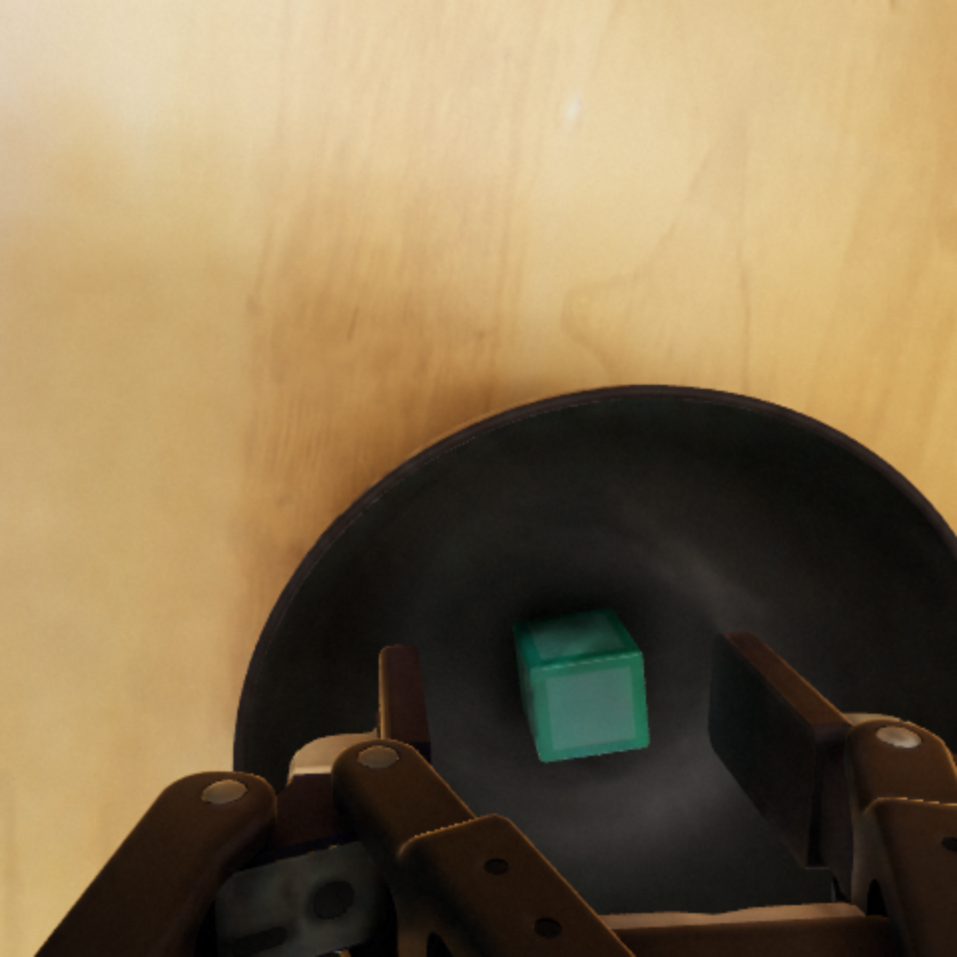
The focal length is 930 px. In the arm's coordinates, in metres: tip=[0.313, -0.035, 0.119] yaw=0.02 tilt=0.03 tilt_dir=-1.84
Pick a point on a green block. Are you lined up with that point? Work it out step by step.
Green block: pixel (561, 696)
Spot straight below the gripper: (494, 531)
Gap right in the picture ≈ 0.013 m
Gap up in the picture ≈ -0.034 m
Picture right, in the arm's axes = (cos(yaw), sin(yaw)) = (cos(0.02), sin(0.02)) = (1.000, 0.020)
Picture up, in the arm's axes = (-sin(yaw), cos(yaw)) = (-0.020, 1.000)
Move = gap right × picture right + gap up × picture up = 0.013 × (1.000, 0.020) + (-0.034) × (-0.020, 1.000) = (0.014, -0.034) m
Target = tip + move = (0.313, -0.035) + (0.014, -0.034) = (0.327, -0.069) m
Length of the move = √(0.014² + (-0.034)²) = 0.037 m
Lined up (within 0.02 m)? 0.037 ≥ 0.02, so no
